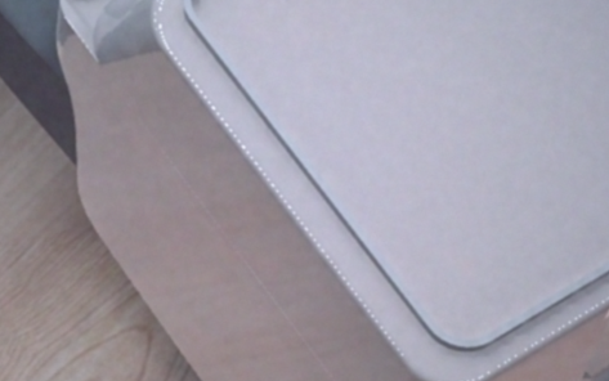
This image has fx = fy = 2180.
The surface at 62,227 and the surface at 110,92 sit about 4.6 inches from each other.
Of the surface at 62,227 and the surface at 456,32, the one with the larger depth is the surface at 62,227.
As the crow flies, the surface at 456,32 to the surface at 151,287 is 4.7 inches.
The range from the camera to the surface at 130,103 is 19.9 inches.
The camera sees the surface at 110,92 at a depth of 20.3 inches.
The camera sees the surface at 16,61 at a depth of 22.5 inches.
